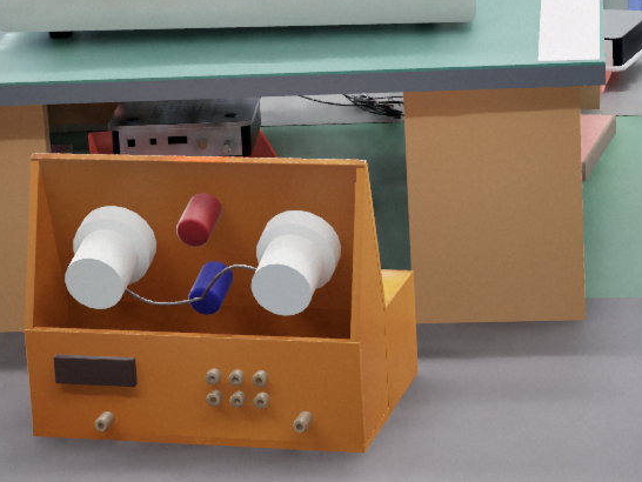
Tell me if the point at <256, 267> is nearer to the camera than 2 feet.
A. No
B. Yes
A.
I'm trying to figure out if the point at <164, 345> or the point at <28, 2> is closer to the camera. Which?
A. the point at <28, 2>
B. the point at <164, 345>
B.
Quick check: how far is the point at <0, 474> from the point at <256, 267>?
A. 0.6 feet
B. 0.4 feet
A.
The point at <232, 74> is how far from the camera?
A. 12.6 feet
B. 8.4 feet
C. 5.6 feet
C.
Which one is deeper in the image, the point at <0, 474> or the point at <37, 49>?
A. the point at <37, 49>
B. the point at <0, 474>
A.
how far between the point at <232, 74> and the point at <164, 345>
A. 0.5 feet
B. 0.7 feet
B.
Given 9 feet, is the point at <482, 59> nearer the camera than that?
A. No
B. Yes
B.
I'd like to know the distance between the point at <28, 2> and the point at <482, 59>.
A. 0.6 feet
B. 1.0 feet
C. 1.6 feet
B.
